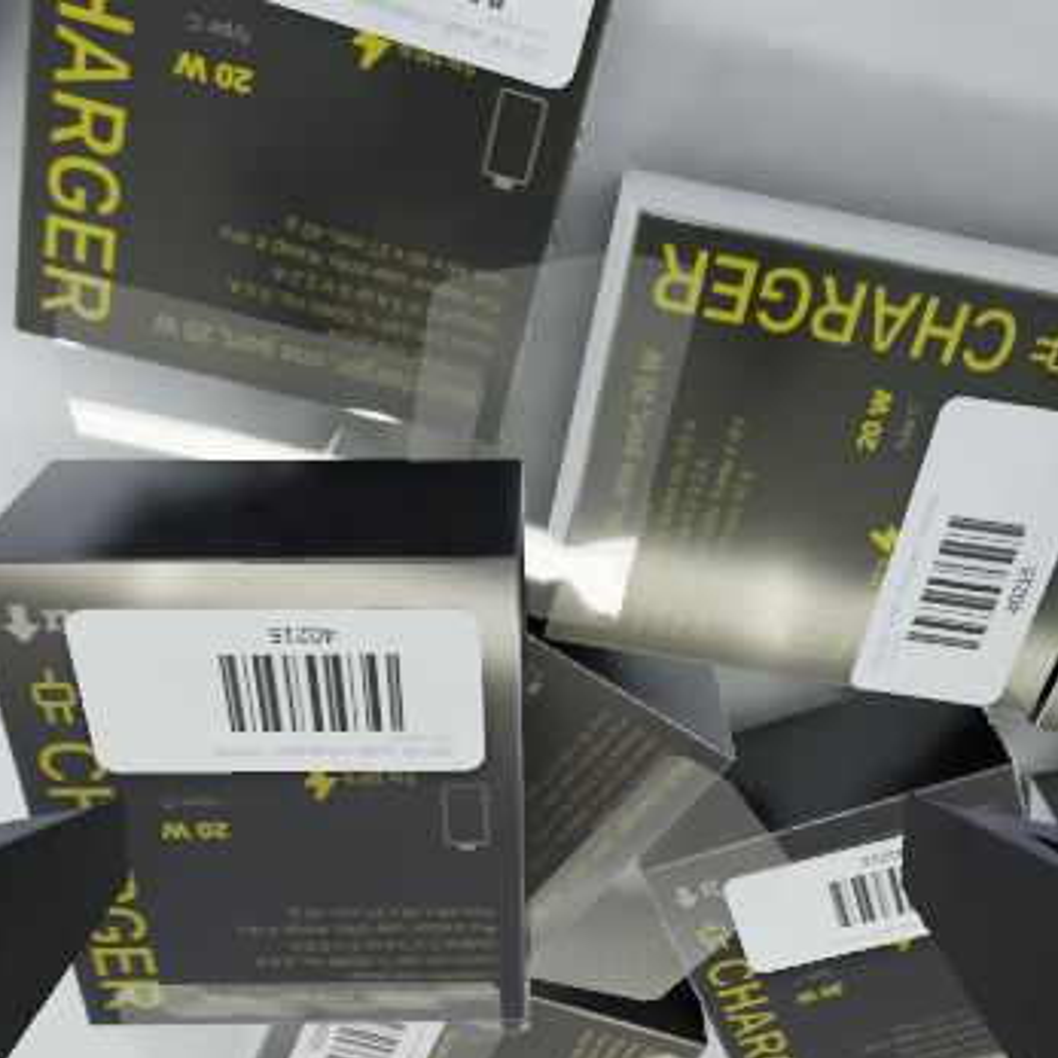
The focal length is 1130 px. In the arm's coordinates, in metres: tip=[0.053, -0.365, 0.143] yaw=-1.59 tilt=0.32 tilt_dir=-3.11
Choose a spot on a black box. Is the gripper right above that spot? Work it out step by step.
Black box: pixel (736, 522)
Spot straight below the gripper: (526, 524)
Gap right in the picture ≈ 0.034 m
Gap up in the picture ≈ -0.001 m
Picture right, in the arm's axes = (cos(yaw), sin(yaw)) = (cos(-1.59), sin(-1.59)) = (-0.019, -1.000)
Picture up, in the arm's axes = (-sin(yaw), cos(yaw)) = (1.000, -0.019)
Move = gap right * picture right + gap up * picture up = 0.034 * (-0.019, -1.000) + (-0.001) * (1.000, -0.019) = (-0.002, -0.034) m
Goal = tip + move = (0.053, -0.365) + (-0.002, -0.034) = (0.051, -0.399) m
Distance to move = sqrt((-0.002)^2 + (-0.034)^2) = 0.034 m
Lined up (within 0.02 m)? 0.034 >= 0.02, so no
